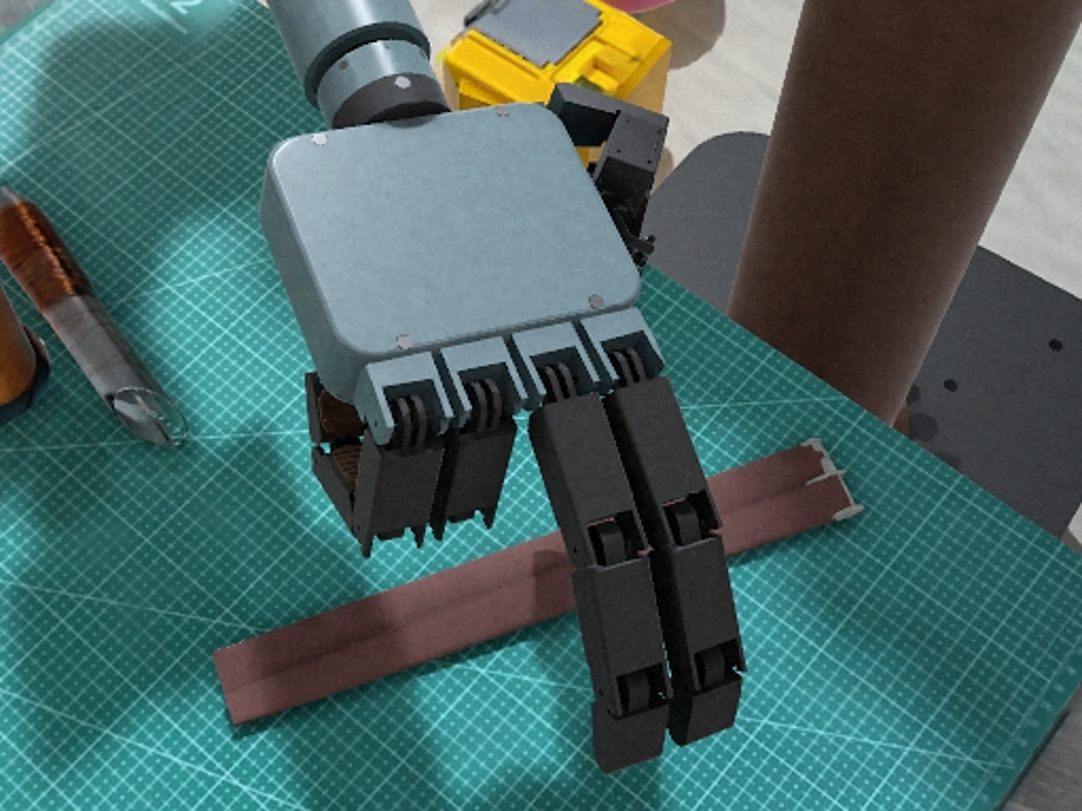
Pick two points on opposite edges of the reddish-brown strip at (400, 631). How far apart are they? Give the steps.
Physical size: about 3.4 cm
Edges: (386, 590), (412, 666)
Size in pixels = sqrt((412 - 386)^2 + (666 - 590)^2) = 80 px
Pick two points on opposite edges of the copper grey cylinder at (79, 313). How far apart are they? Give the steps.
Physical size: about 2.4 cm
Edges: (55, 331), (99, 300)
Size in pixels = sqrt((99 - 55)^2 + (331 - 300)^2) = 54 px
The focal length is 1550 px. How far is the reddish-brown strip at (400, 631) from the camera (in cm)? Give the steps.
Distance = focal length * physical size / size in pixels = 1550 * 3.4 / 80 = 65.9 cm
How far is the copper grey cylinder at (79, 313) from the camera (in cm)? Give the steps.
Distance = focal length * physical size / size in pixels = 1550 * 2.4 / 54 = 68.9 cm
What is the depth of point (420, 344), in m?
0.477
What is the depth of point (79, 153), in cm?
78.1
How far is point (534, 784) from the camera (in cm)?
61.2
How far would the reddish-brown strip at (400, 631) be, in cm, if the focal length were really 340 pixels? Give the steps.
Distance = focal length * physical size / size in pixels = 340 * 3.4 / 80 = 14.4 cm
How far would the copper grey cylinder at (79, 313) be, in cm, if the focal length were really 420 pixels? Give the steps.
Distance = focal length * physical size / size in pixels = 420 * 2.4 / 54 = 18.7 cm
